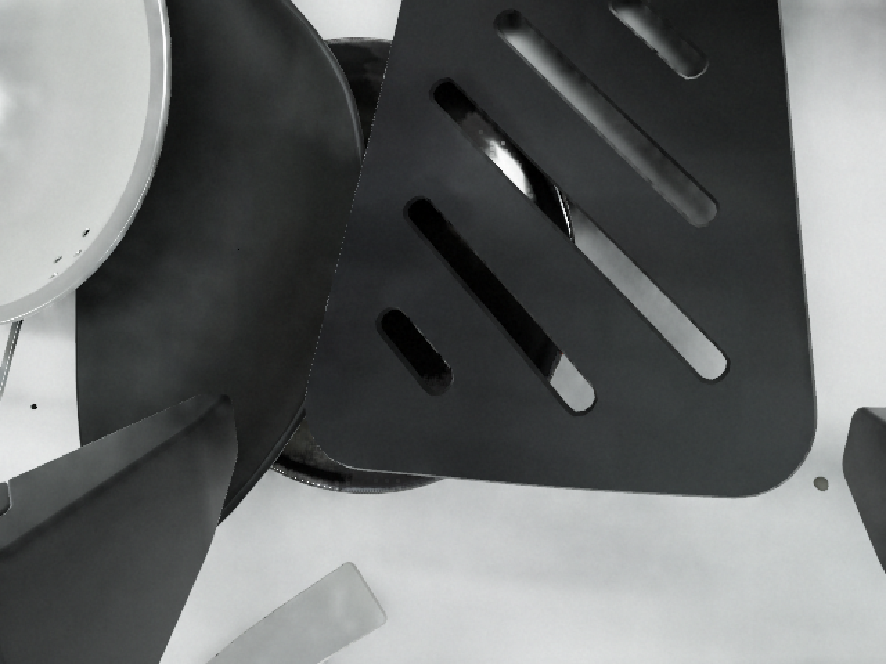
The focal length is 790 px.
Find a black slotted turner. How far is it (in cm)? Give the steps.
Pixel: (737, 273)
Edge pixels: (340, 249), (802, 249)
Apparent span = 802 - 340 = 462 px
Physical span: about 7.3 cm
Depth = focal length * physical span / apparent span = 790 * 7.3 / 462 = 12.5 cm
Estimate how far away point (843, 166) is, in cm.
14.1
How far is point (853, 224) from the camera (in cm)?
14.2
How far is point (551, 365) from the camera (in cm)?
15.7
